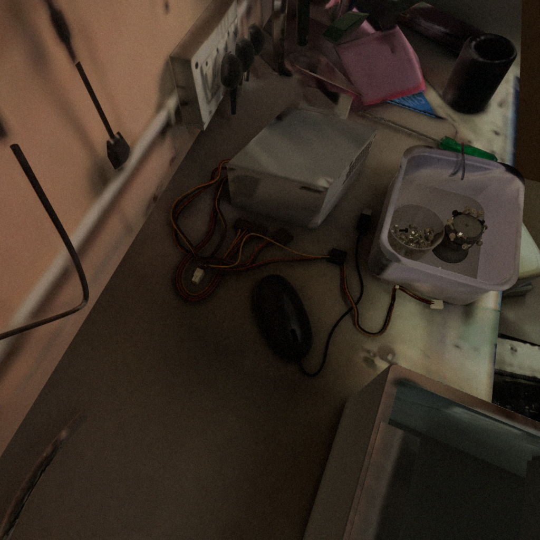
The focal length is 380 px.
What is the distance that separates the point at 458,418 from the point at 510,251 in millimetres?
219

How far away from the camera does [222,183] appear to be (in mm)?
501

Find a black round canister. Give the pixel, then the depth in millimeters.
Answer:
(472,63), 559 millimeters

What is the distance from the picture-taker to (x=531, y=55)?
1200 mm

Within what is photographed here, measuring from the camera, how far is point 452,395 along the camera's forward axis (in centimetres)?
25.5

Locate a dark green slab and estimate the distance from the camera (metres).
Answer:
[353, 22], 0.530 metres

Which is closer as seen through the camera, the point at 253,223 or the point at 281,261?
the point at 281,261

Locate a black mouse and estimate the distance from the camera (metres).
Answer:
[270,305], 0.422 metres

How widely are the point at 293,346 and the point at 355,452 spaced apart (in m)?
0.156

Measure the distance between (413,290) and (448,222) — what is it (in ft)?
0.295

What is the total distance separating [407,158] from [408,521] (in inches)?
15.68

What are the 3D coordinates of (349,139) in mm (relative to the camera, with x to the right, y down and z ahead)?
(100, -163, 470)

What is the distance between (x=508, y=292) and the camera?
1.288 metres

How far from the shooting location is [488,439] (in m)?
0.310

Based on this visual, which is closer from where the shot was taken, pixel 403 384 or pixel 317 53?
pixel 403 384

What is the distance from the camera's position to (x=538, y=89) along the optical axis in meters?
1.276

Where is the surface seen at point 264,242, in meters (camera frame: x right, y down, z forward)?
(-0.007, -0.036, 0.493)

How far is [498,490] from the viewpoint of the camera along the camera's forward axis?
14.10 inches

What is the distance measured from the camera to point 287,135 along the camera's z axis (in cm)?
47.2

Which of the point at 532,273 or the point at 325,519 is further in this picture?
the point at 532,273
